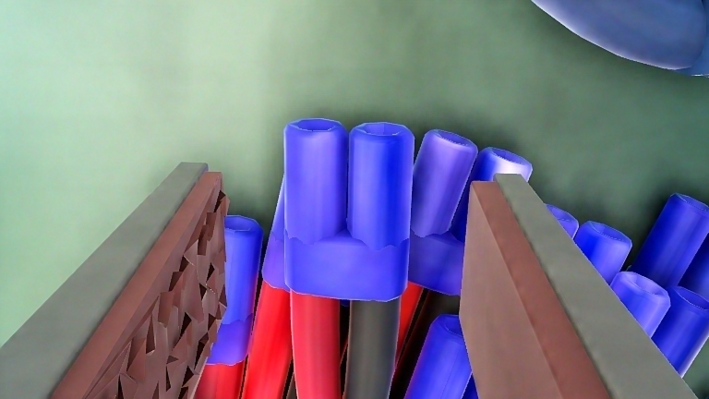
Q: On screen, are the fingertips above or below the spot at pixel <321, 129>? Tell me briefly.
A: In the picture, the fingertips are below the spot at pixel <321, 129>.
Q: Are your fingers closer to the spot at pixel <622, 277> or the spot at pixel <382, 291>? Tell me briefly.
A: The spot at pixel <382, 291> is the closer one.
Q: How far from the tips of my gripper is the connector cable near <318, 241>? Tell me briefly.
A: That's about 13 mm.
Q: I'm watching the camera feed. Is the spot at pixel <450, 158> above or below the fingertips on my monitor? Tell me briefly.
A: In the frame, the spot at pixel <450, 158> is above the fingertips.
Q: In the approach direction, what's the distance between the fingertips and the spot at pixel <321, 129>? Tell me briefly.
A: Approx. 17 mm.
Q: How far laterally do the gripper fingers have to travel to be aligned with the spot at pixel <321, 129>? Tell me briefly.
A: Estimate: 4 mm to the left.
